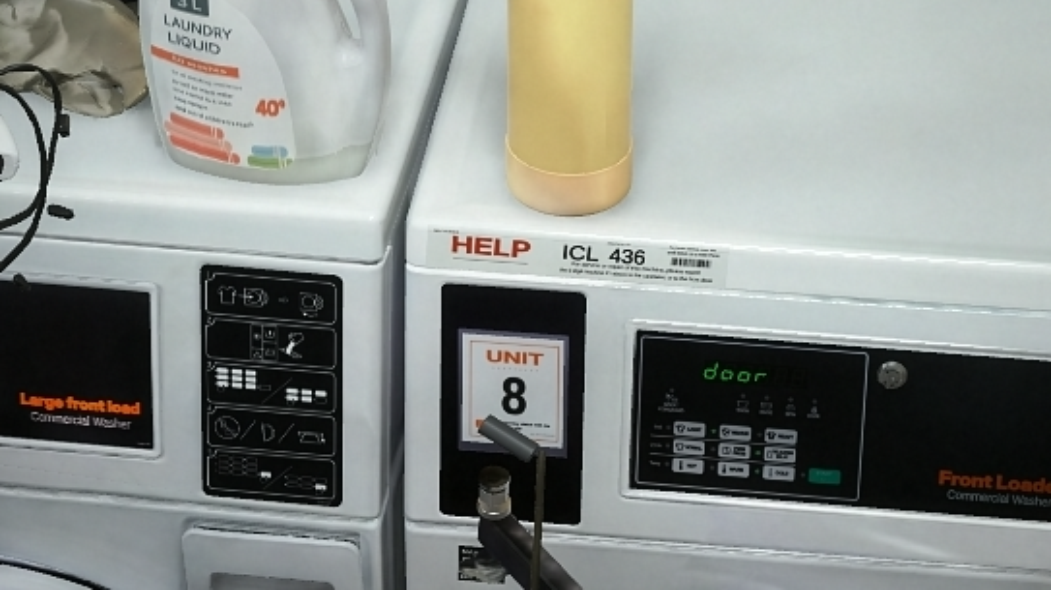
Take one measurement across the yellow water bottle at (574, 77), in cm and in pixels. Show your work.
Real size: about 9.1 cm
Edge pixels: (507, 77), (632, 77)
Size in pixels = 632 - 507 = 125 px
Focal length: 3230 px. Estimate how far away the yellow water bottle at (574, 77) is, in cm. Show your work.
Depth = focal length * real size / size in pixels = 3230 * 9.1 / 125 = 235.1 cm
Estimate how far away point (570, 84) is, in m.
2.311
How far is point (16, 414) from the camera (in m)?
2.455
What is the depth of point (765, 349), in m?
2.365
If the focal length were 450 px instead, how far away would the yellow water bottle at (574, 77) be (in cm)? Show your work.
Depth = focal length * real size / size in pixels = 450 * 9.1 / 125 = 32.8 cm
